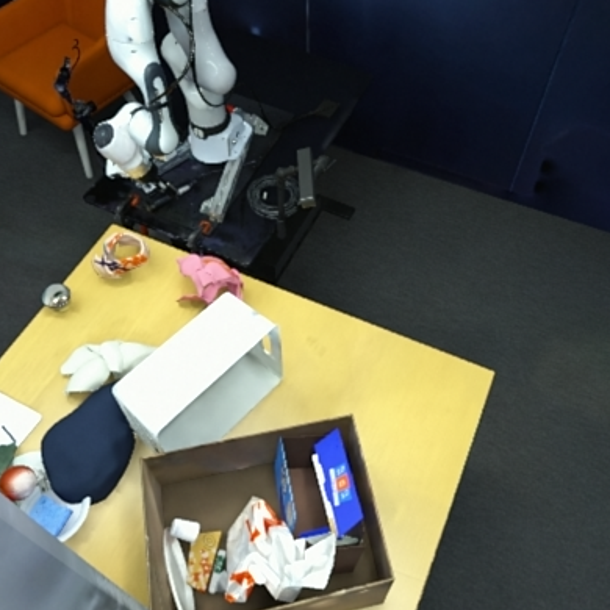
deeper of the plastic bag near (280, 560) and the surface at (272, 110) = surface at (272, 110)
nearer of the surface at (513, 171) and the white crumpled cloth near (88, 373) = white crumpled cloth near (88, 373)
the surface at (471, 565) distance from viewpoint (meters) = 2.25
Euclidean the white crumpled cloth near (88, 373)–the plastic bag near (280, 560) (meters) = 0.73
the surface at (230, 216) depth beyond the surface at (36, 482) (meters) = 0.51
